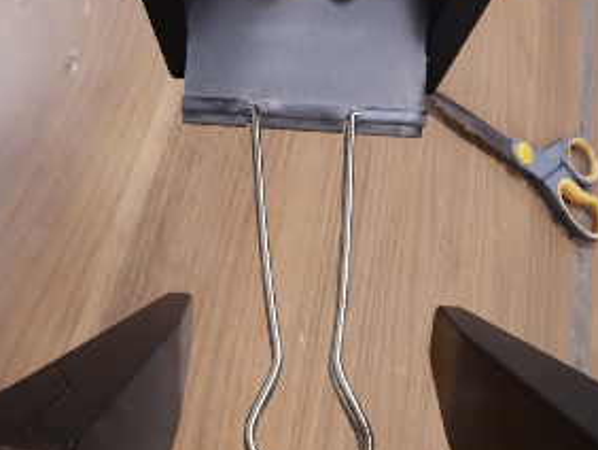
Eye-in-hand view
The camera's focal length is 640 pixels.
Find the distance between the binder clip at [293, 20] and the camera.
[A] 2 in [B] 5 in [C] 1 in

[B]

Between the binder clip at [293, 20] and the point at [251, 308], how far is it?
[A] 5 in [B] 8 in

[B]

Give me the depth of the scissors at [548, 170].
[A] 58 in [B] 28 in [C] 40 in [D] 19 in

[D]

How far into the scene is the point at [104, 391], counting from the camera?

3 in.

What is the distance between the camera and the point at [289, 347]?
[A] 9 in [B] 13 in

[B]

